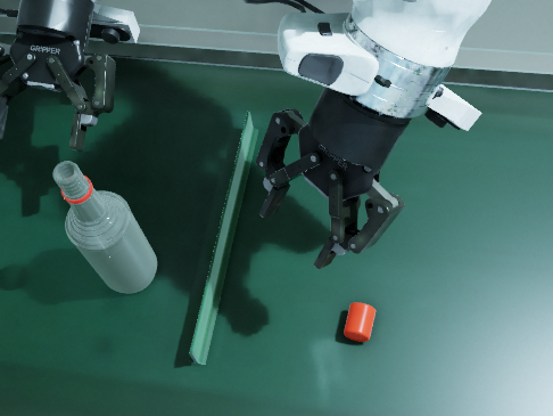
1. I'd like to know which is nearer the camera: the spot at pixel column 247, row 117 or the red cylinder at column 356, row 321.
red cylinder at column 356, row 321
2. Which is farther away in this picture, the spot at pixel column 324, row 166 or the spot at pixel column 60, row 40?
spot at pixel column 60, row 40
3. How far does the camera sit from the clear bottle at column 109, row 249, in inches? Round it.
27
